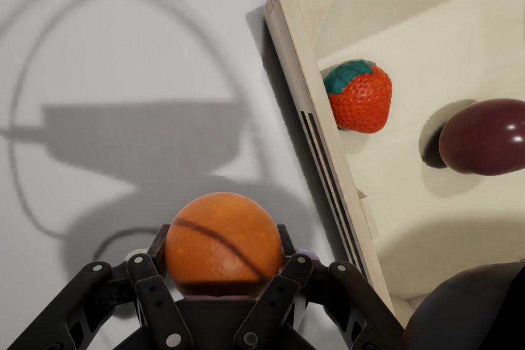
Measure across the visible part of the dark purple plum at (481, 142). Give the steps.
Physical span ≈ 4.7 cm
Endpoints: (481, 101), (481, 175)
Span in the image = 175 − 101 = 74 px
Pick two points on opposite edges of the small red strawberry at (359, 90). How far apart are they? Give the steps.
Physical span ≈ 4.8 cm
Endpoints: (350, 60), (373, 133)
Span in the image = √((373 − 350)² + (133 − 60)²) = 77 px
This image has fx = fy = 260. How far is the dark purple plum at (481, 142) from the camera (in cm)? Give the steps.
Distance from the camera = focal length × physical span ÷ span in the image = 260 × 4.7 ÷ 74 = 16.5 cm
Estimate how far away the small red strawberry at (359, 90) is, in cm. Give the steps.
Distance from the camera = focal length × physical span ÷ span in the image = 260 × 4.8 ÷ 77 = 16.2 cm
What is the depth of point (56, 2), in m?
0.175
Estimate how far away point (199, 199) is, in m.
0.156
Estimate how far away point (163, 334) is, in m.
0.088
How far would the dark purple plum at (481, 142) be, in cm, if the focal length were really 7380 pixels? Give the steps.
Distance from the camera = focal length × physical span ÷ span in the image = 7380 × 4.7 ÷ 74 = 468.7 cm
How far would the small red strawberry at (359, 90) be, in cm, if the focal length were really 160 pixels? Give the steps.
Distance from the camera = focal length × physical span ÷ span in the image = 160 × 4.8 ÷ 77 = 10.0 cm
